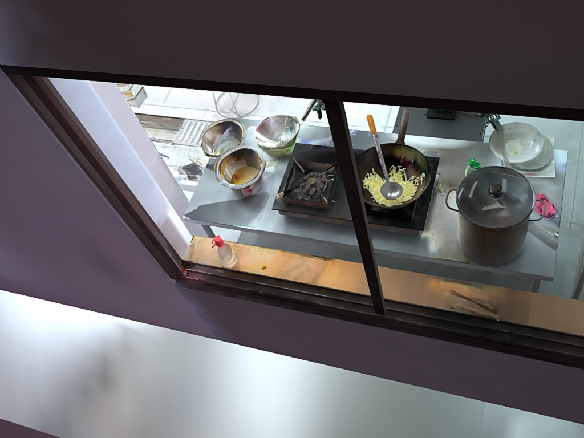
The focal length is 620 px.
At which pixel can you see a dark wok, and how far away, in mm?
[369, 161], 2932 mm

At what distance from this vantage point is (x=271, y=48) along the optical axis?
4.842 ft

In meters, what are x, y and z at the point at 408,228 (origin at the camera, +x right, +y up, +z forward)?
(0.531, -0.043, 2.836)

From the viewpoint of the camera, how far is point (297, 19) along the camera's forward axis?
4.505 ft

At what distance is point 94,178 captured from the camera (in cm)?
238.7

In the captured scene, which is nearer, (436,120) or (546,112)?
(546,112)

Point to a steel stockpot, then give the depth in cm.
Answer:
(506, 244), 260.6 cm

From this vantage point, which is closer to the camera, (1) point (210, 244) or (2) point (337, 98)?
(2) point (337, 98)

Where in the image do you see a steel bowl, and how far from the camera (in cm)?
(226, 133), 348.9 cm

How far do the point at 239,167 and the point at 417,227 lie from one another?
1043mm

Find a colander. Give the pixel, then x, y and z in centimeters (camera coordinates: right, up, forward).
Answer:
(280, 136), at (-6.3, 44.9, 337.2)

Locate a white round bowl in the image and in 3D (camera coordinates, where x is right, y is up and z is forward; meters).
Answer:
(525,146), at (1.112, 0.344, 2.967)

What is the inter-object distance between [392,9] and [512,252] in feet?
5.576

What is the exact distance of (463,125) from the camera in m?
3.727

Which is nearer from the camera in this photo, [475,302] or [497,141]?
[475,302]

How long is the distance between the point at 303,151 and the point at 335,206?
39.5 centimetres

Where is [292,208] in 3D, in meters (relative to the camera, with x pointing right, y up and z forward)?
(0.004, 0.051, 3.031)

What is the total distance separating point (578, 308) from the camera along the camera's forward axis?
8.583 feet

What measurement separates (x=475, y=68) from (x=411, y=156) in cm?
155.4

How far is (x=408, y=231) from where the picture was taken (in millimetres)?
2882

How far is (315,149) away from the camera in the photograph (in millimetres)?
3198

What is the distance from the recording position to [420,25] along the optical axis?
128.6 cm

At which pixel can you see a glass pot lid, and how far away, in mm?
[479, 202], 2543 mm
